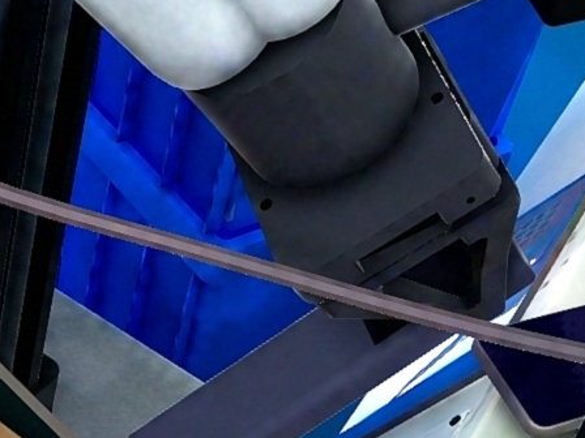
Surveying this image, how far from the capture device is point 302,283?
0.348m

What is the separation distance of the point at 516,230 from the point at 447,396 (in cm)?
22.2

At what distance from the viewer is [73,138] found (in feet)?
3.663

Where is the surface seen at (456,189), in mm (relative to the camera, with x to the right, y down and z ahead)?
(44, -8, 422)

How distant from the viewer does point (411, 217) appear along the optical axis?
424 millimetres

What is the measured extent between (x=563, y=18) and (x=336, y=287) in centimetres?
12.8

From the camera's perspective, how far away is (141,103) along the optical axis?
153.4cm

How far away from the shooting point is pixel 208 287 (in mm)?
1524

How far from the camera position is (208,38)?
1.330 feet

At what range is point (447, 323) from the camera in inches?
13.45

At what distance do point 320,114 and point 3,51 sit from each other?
61.9 centimetres

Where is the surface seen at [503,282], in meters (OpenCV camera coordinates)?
(0.067, 0.020, 0.499)

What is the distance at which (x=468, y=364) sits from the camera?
3.011ft

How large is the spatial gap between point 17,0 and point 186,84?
58.5 centimetres

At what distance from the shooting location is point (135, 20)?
0.408 m

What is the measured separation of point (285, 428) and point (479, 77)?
1.102m

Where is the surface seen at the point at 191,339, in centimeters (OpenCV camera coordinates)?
(-10.0, 12.0, 157.9)

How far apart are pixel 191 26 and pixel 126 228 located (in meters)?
0.076
